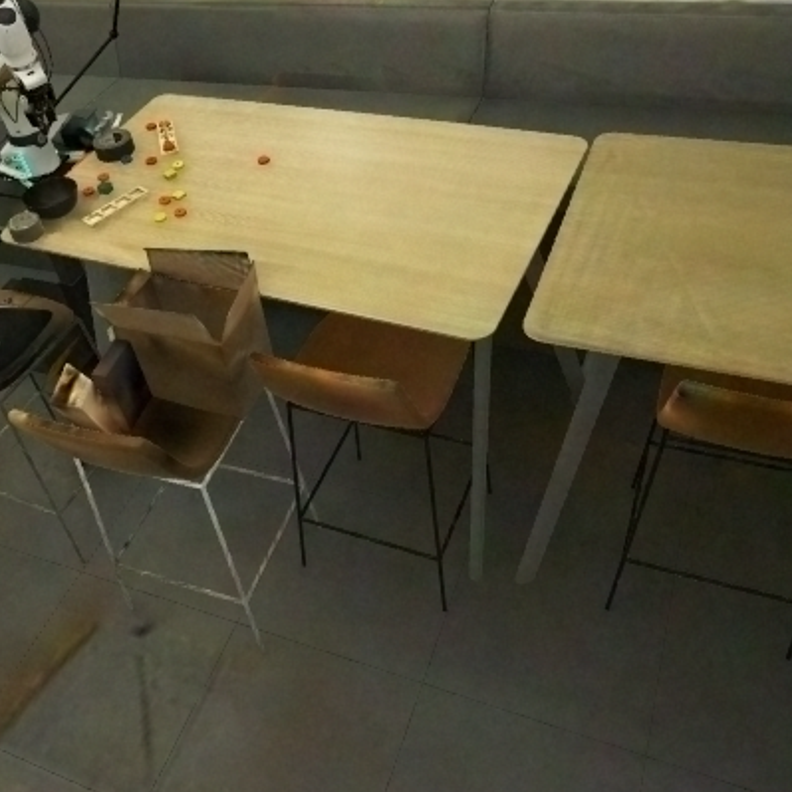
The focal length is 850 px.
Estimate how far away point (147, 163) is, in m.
2.689
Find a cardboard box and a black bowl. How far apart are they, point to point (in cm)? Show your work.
Cardboard box: pixel (193, 364), depth ≈ 212.7 cm
Black bowl: pixel (64, 189), depth ≈ 261.2 cm
Gap across the image ≈ 72.1 cm
Depth gap = 261.2 − 212.7 = 48.5 cm
Total distance = √(gap across the image² + depth gap²) = √(72.1² + 48.5²) = 86.9 cm
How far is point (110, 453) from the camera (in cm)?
193.0
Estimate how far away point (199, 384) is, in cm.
217.9
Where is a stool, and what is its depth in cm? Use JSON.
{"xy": [378, 388], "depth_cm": 188.3}
